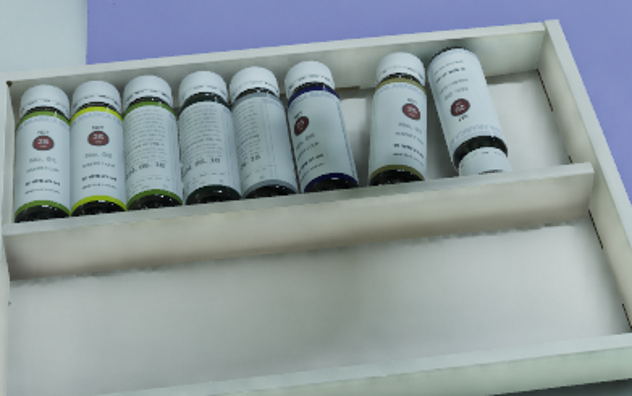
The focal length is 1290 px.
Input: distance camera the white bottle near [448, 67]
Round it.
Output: Close to 0.57 meters.
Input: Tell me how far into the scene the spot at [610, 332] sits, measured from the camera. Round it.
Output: The depth is 0.51 meters.
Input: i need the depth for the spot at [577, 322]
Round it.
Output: Estimated at 0.51 meters.
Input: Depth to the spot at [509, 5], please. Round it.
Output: About 0.64 meters from the camera.
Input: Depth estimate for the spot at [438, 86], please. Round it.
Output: Its depth is about 0.57 meters.
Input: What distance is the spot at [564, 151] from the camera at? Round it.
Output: About 0.57 meters from the camera.
